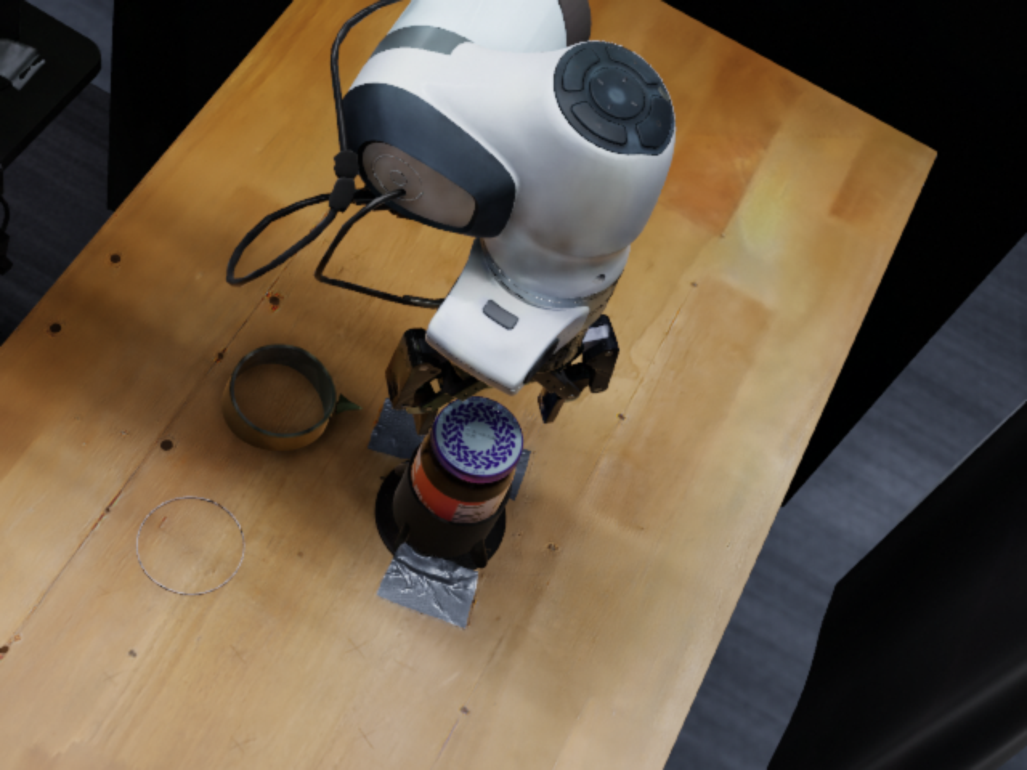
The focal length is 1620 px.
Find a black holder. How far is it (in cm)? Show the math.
Location: (424, 549)
Edges: (377, 495), (502, 541)
Span in the image = √((502 − 377)² + (541 − 495)²) = 133 px
Actual span ≈ 10.3 cm
Distance from the camera = focal length × actual span / span in the image = 1620 × 10.3 / 133 = 125.5 cm
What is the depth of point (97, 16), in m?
2.507
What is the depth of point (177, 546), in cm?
119.6
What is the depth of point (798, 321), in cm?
143.5
